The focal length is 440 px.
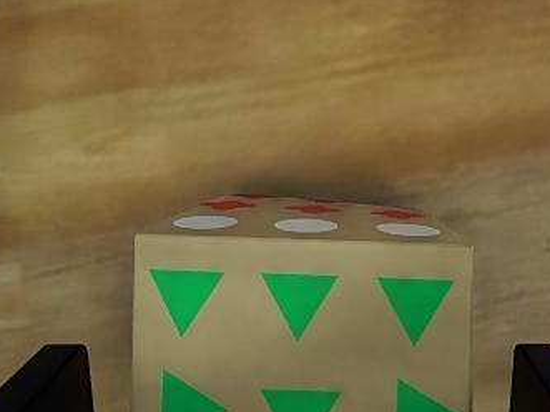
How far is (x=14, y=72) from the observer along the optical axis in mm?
135

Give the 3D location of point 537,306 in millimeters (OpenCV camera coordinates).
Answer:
(77, 28, 123)

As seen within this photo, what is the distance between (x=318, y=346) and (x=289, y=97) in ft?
0.24

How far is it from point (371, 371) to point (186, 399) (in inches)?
1.18

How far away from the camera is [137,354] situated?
7.9 centimetres

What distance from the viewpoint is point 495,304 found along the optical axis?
12.5cm

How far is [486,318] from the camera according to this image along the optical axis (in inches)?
4.95

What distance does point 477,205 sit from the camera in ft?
0.40

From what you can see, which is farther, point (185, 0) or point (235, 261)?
point (185, 0)

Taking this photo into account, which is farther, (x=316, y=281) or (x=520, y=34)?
(x=520, y=34)

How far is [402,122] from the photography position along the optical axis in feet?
0.40

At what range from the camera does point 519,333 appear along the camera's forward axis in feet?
0.41

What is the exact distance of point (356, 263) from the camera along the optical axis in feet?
0.23

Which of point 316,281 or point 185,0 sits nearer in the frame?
point 316,281

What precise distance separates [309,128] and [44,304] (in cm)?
9.2

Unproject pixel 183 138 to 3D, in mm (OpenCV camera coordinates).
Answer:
(-25, -21, 131)

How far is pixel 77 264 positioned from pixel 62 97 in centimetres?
4.9
